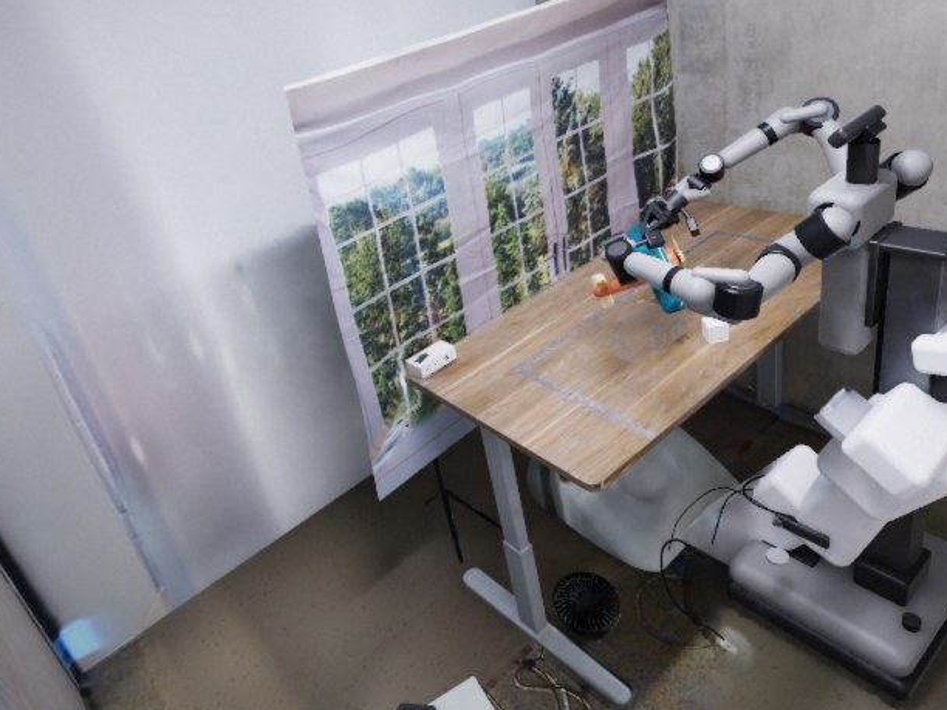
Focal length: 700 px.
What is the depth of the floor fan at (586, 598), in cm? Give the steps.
True size: about 20.3 cm
Edge pixels: (586, 572), (586, 640)
Size in pixels = 640 - 572 = 68 px
Distance = focal length * true size / size in pixels = 700 * 20.3 / 68 = 209.0 cm
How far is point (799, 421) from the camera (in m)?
2.748
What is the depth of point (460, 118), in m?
1.989
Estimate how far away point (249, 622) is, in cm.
250.7
